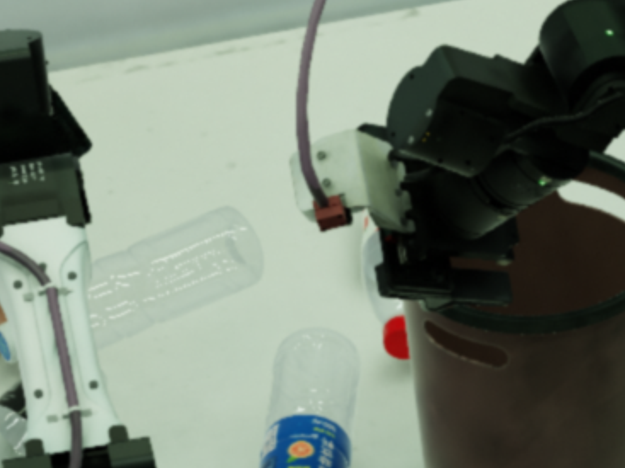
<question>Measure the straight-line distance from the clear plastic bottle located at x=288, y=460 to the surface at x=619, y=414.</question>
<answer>25cm.</answer>
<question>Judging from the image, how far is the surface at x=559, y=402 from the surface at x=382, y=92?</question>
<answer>62cm.</answer>
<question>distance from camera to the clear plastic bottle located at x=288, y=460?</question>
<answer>315cm.</answer>
